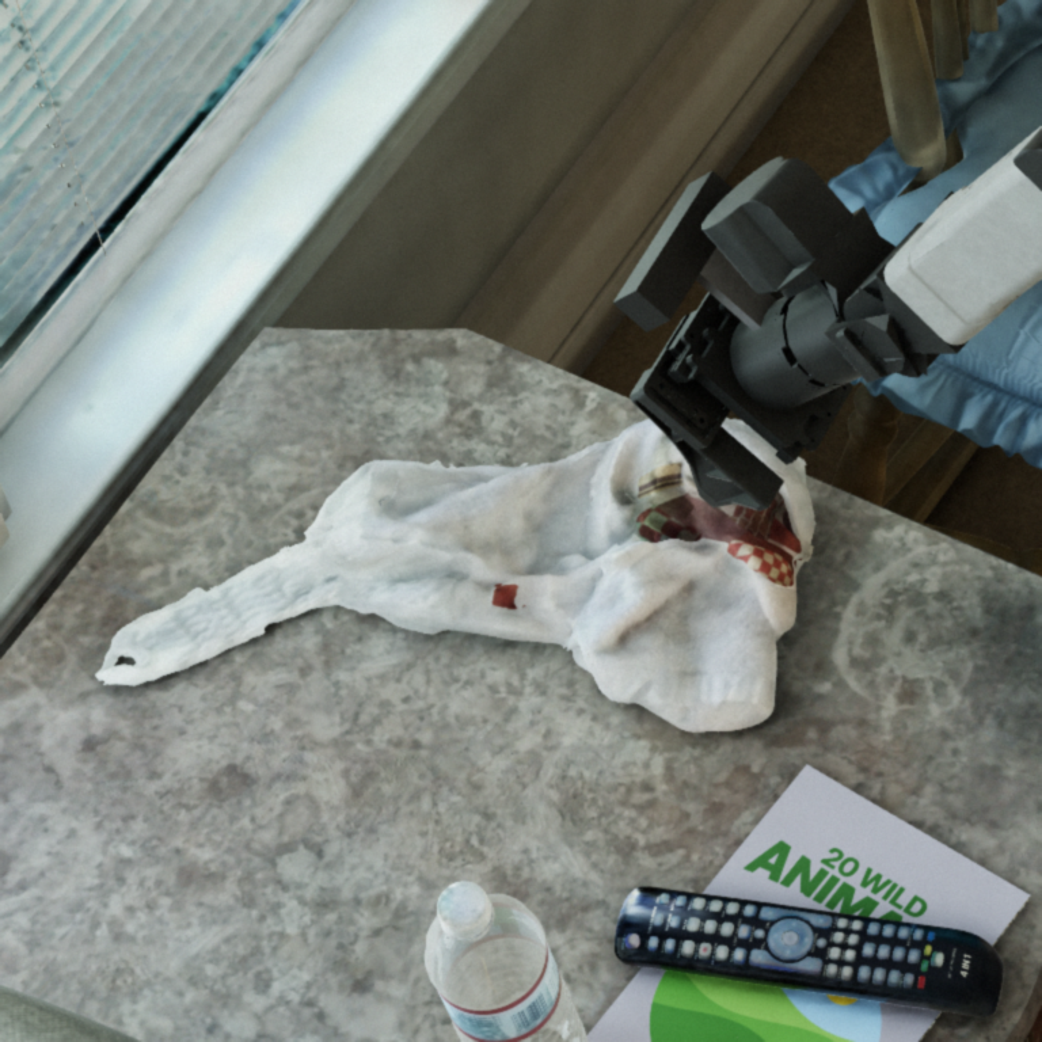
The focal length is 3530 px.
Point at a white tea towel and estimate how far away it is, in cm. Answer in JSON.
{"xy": [623, 592], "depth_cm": 208.5}
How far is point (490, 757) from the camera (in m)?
2.076
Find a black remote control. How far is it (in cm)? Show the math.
Location: (727, 946)
Edges: (617, 922), (1003, 978)
Size in pixels = sqrt((1003 - 617)**2 + (978 - 922)**2) = 390 px
Physical size ~ 21.6 cm
Distance from the camera = focal length * physical size / size in pixels = 3530 * 21.6 / 390 = 195.5 cm
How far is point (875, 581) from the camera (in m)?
2.116
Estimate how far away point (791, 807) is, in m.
2.027
